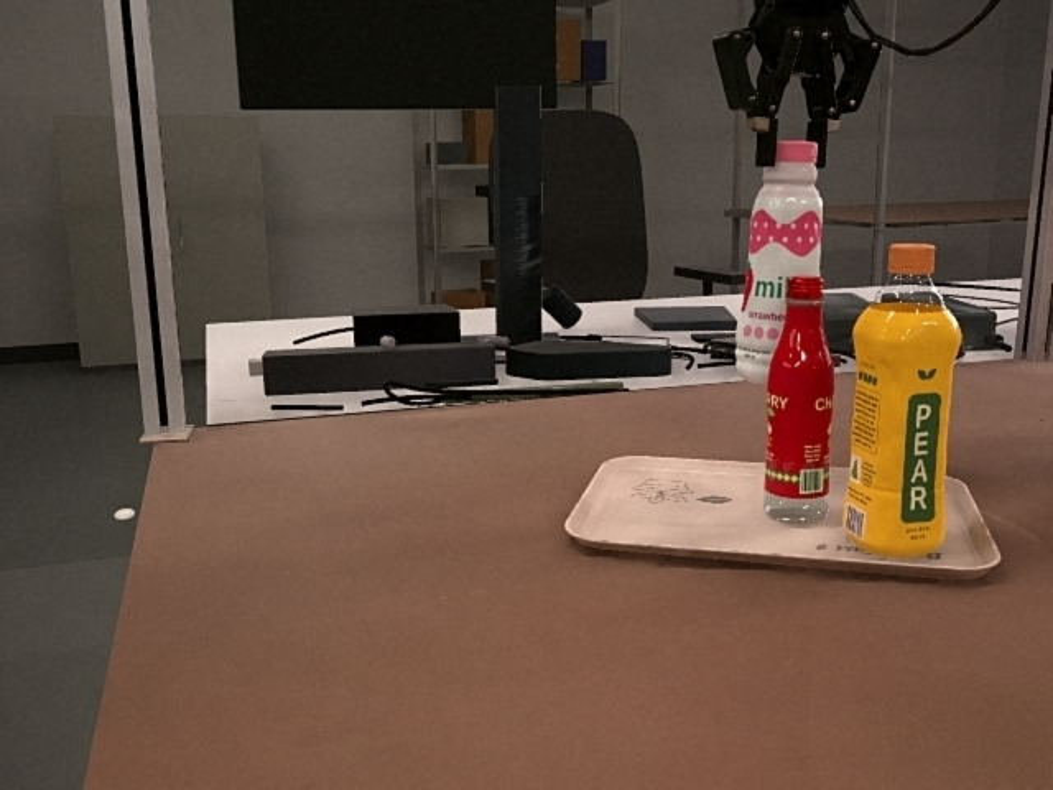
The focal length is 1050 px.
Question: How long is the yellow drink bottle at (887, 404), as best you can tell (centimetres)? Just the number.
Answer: 19.7

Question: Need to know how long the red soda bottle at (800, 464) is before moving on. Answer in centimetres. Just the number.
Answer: 17.3

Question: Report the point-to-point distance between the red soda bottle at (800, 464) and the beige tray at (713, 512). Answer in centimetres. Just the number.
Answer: 8.3

